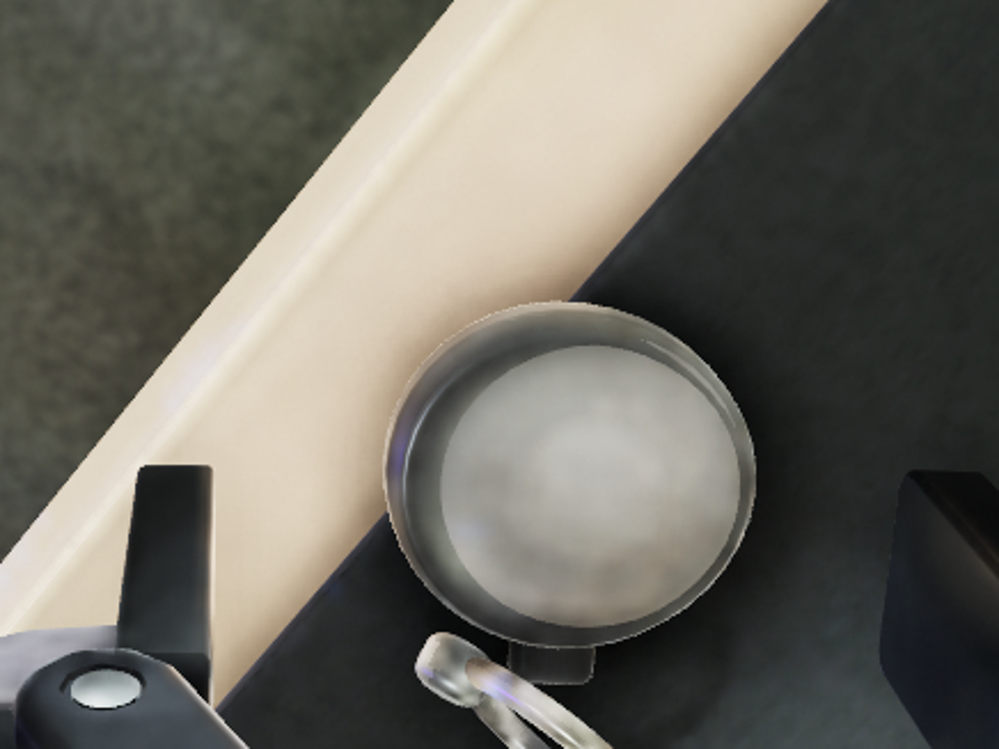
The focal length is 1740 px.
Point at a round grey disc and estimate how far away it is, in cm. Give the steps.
Location: (532, 537)
Edges: (430, 689), (660, 327)
Apparent size = √((660 − 430)² + (689 − 327)²) = 429 px
Actual size ≈ 4.4 cm
Depth = focal length × actual size ÷ apparent size = 1740 × 4.4 ÷ 429 = 17.8 cm
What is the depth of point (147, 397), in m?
0.21
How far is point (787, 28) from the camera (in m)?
0.18
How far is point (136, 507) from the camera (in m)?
0.15
